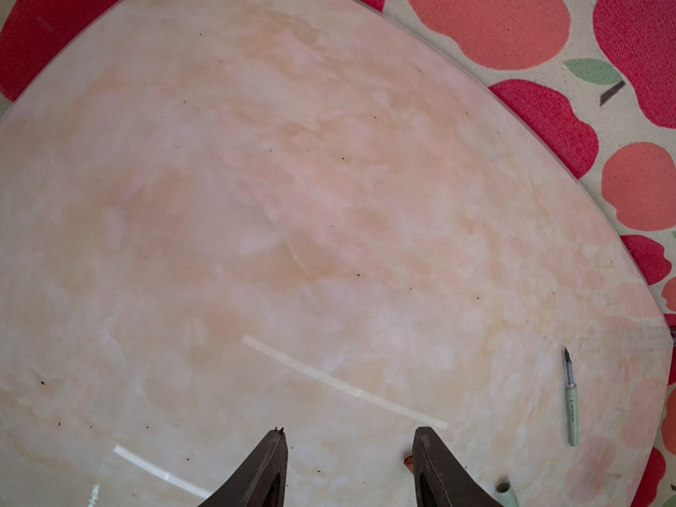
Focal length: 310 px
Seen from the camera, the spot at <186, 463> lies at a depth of 0.14 m.
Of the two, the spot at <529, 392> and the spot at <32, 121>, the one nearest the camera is the spot at <32, 121>.
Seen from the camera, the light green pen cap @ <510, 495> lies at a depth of 0.19 m.
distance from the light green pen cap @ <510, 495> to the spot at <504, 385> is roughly 0.11 m
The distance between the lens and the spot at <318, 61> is 0.22 m.
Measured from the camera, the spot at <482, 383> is 0.21 m away.
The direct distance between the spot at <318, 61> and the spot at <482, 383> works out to 0.28 m.
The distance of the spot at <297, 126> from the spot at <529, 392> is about 0.29 m.
